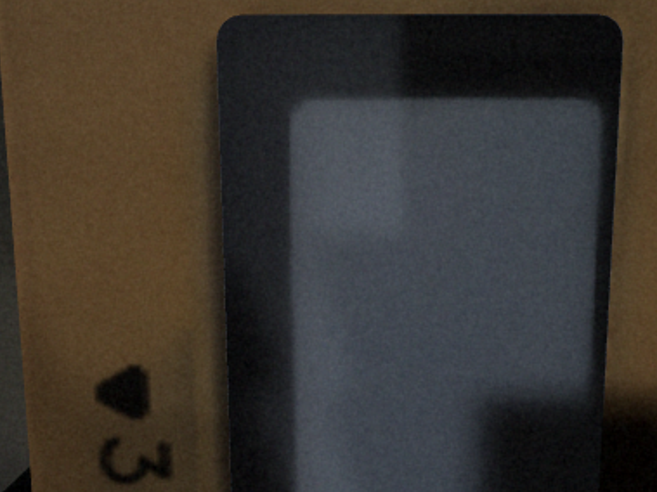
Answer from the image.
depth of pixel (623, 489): 4.5 inches
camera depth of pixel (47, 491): 4.5 inches
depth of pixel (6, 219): 15.0 inches
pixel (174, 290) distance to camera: 4.3 inches
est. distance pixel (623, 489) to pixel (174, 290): 2.4 inches
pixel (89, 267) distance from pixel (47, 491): 1.1 inches
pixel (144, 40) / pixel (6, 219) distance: 11.7 inches
